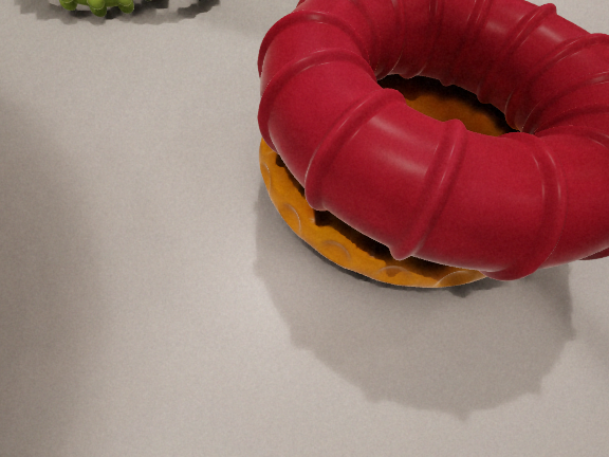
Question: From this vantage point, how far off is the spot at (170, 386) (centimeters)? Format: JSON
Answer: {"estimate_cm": 7.8}

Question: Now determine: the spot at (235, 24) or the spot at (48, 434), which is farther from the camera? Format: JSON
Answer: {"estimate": "spot at (235, 24)"}

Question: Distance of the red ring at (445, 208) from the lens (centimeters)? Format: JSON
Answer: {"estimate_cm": 5.7}

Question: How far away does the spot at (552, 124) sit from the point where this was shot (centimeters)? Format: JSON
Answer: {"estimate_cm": 7.7}

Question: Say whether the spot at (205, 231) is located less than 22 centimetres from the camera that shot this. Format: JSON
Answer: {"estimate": true}

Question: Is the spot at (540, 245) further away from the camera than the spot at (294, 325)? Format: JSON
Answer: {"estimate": false}

